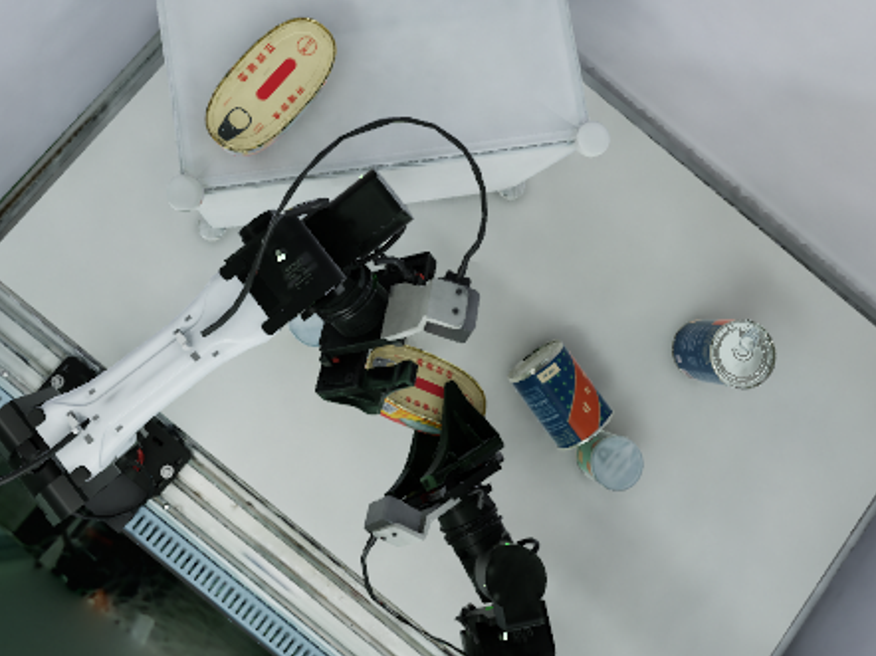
[request] Quick check: the blue can @ (565, 415) wider than 4.4 inches?
A. No
B. Yes
[reply] A. No
[request] wondering how long the blue can @ (565, 415) is
A. 5 inches
B. 11 inches
[reply] A. 5 inches
[request] depth from camera for the blue can @ (565, 415)
A. 94 inches
B. 41 inches
C. 27 inches
D. 62 inches
[reply] B. 41 inches
